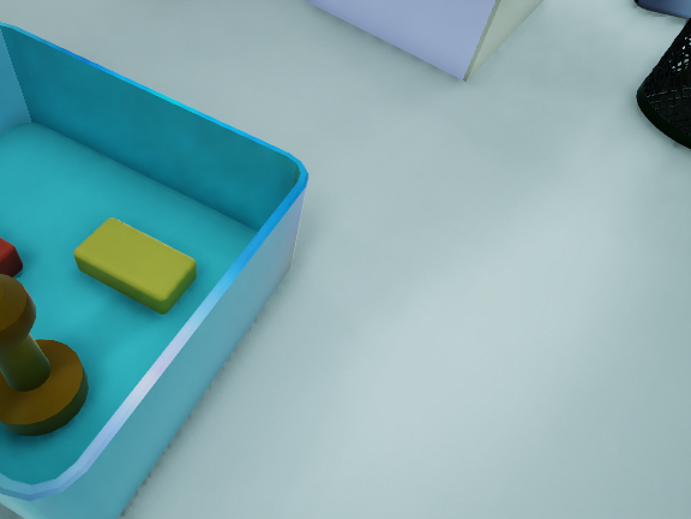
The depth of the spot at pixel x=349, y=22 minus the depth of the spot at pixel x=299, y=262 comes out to 4.9 inches.
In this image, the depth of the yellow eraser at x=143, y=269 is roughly 7.5 inches.
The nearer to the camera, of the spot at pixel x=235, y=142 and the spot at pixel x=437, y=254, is the spot at pixel x=235, y=142.
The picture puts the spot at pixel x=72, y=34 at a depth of 11.5 inches.
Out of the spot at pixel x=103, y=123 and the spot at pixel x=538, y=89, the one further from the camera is the spot at pixel x=538, y=89.
